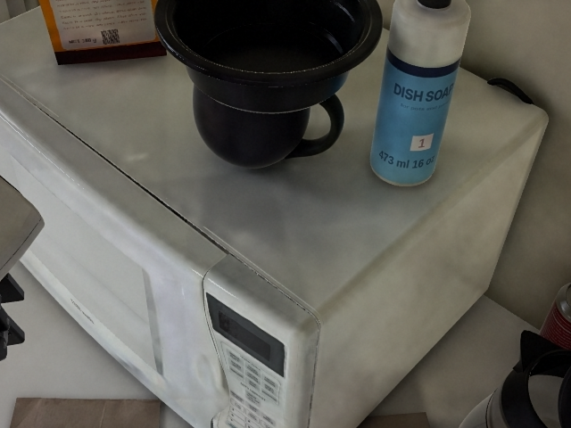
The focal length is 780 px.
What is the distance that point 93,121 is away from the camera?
2.488 ft

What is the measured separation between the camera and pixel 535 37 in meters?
0.777

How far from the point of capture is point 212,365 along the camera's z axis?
2.365 ft

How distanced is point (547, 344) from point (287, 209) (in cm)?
27.0

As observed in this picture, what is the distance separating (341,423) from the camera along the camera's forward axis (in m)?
0.806

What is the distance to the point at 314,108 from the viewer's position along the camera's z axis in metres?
0.785

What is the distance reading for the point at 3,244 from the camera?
33.5 centimetres

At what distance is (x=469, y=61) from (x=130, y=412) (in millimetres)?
546

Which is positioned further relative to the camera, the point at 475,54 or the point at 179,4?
the point at 475,54

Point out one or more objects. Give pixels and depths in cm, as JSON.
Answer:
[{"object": "blue label soap bottle", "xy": [423, 29], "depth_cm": 58.8}]

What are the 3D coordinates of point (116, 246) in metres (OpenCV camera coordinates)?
(-0.156, 0.030, 0.719)

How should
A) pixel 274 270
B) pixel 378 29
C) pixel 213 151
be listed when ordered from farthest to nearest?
pixel 213 151, pixel 274 270, pixel 378 29

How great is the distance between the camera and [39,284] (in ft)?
3.306

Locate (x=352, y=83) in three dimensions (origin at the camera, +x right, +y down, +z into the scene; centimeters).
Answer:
(7.1, -13.7, 81.6)

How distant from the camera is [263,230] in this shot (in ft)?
2.189

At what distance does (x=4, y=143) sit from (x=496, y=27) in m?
0.520

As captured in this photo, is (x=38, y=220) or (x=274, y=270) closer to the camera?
(x=38, y=220)

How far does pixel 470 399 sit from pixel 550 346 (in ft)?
0.741
